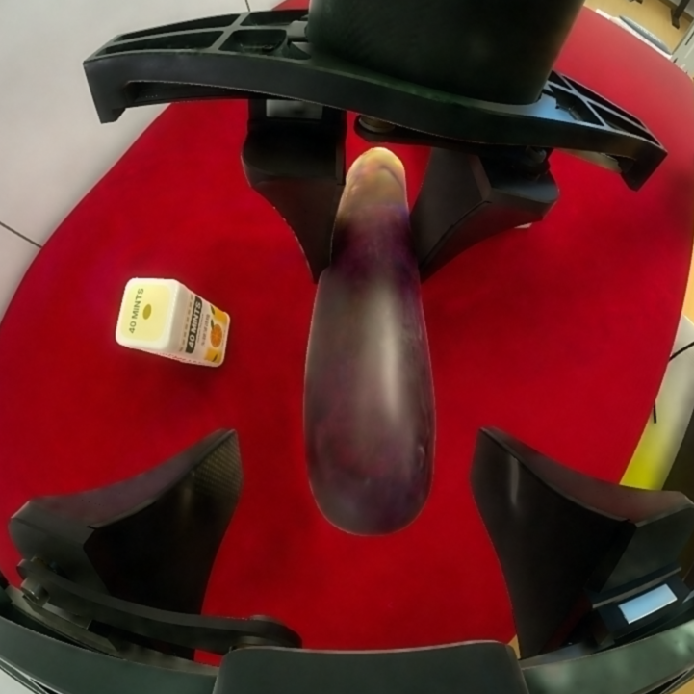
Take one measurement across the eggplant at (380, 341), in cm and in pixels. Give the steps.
True span ≈ 3.9 cm
Endpoints: (308, 341), (428, 341)
Span in pixels = 428 - 308 = 120 px
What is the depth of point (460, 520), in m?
0.225
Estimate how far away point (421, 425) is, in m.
0.103
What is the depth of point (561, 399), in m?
0.238
